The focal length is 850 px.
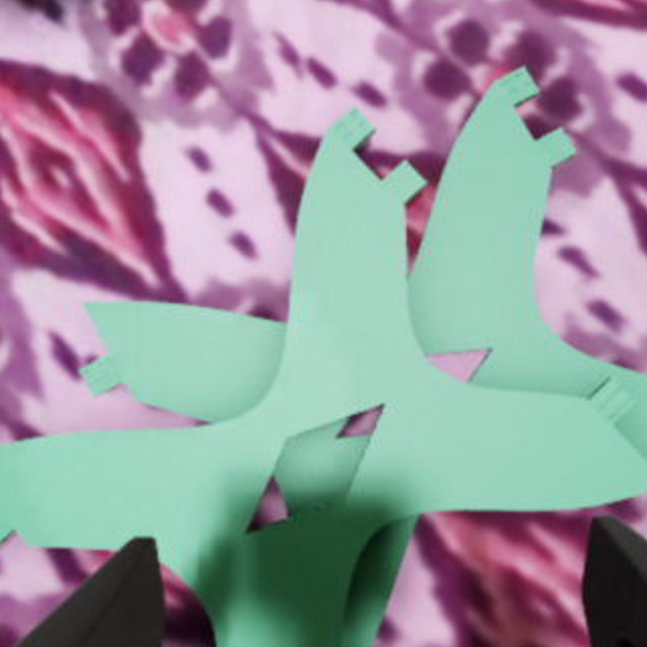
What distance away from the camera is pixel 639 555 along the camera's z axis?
0.095 metres

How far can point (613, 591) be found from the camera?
0.100 m

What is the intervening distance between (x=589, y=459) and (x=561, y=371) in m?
0.024

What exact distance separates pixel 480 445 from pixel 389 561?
3.7cm

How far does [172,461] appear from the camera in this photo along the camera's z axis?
0.214 metres

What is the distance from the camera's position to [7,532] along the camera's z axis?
0.213 m

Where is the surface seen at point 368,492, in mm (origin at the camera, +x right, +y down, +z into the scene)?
(12, 42, 212)

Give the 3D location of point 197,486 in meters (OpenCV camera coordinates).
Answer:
(-0.031, 0.041, 0.213)

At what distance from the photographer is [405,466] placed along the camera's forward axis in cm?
21.3

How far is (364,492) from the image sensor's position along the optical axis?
0.697ft

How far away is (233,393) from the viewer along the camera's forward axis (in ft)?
0.726

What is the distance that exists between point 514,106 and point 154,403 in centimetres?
12.6

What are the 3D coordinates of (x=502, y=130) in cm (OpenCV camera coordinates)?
(4.9, -5.3, 22.8)

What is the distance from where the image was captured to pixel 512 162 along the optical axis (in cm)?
22.7

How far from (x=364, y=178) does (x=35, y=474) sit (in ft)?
0.367

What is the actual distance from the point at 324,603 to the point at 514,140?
0.428 ft

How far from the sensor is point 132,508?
21.3 cm

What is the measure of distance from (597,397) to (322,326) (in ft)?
0.238
